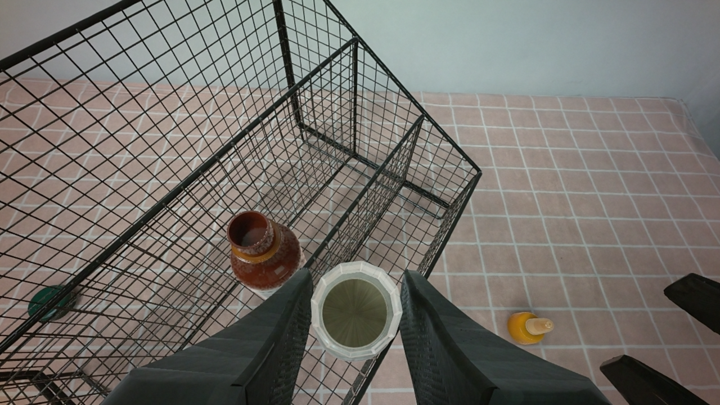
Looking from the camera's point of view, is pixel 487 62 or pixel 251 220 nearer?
pixel 251 220

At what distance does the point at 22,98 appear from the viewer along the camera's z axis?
0.421m

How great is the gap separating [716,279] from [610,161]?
19.0 cm

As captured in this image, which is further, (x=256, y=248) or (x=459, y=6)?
(x=459, y=6)

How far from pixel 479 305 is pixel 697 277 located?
0.200 meters

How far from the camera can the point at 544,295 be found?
13.46 inches

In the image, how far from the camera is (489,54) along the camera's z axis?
428 mm

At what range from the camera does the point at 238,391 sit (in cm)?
4.5

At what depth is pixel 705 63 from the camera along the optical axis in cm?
45.5

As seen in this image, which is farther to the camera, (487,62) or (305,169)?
(487,62)

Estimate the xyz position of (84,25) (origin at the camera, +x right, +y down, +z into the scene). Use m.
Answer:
(-0.146, -0.094, 0.153)

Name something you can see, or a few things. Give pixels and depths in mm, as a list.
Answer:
- black wire rack (22, 55): 139 mm
- seasoning bottle (372, 309): 129 mm

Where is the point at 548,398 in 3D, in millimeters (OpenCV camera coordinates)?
(30, 31, 45)

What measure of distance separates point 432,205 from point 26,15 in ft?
1.852

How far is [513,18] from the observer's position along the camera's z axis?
1.252ft

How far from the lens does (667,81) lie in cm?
48.5

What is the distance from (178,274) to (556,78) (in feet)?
2.022

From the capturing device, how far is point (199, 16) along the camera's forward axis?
36.6 cm
